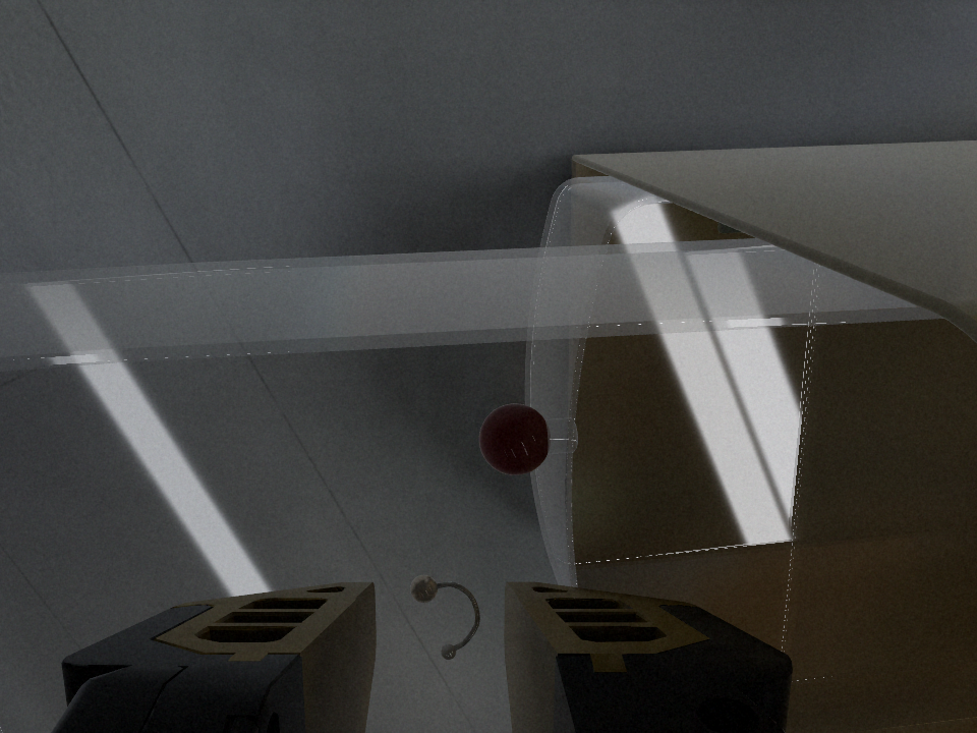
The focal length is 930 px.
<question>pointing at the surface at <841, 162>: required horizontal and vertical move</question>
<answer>89 mm to the right, then 74 mm up.</answer>
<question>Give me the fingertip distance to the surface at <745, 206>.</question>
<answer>87 mm.</answer>
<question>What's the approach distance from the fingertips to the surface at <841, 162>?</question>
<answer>68 mm.</answer>
